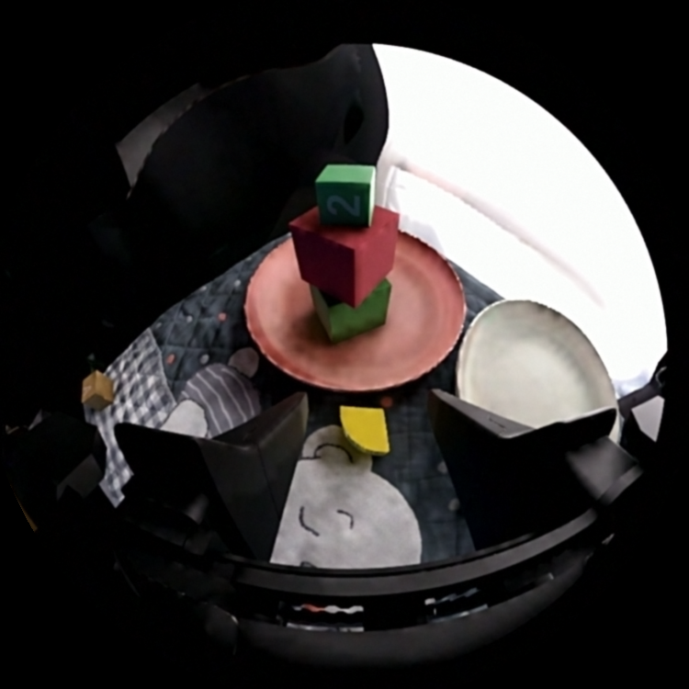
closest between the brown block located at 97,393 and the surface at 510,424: The surface at 510,424
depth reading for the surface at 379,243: 13.9 centimeters
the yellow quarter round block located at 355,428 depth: 14.9 centimeters
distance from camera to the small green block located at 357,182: 10.5 centimeters
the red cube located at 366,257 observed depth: 13.4 centimeters
